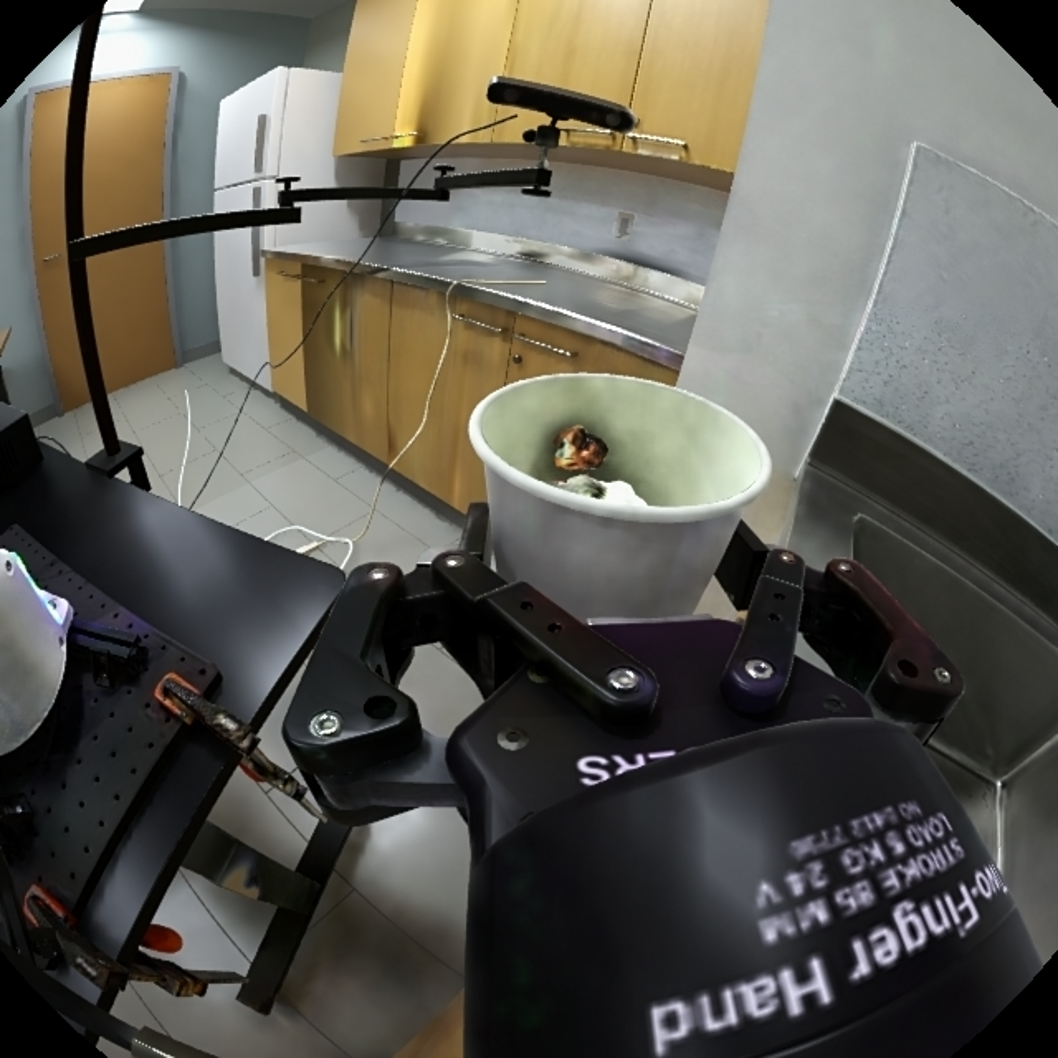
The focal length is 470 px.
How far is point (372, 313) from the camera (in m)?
1.395
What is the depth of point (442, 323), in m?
1.238
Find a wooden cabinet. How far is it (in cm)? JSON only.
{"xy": [351, 404], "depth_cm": 169.0}
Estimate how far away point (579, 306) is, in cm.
105.1
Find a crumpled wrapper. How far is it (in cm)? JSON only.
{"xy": [577, 452], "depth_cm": 16.1}
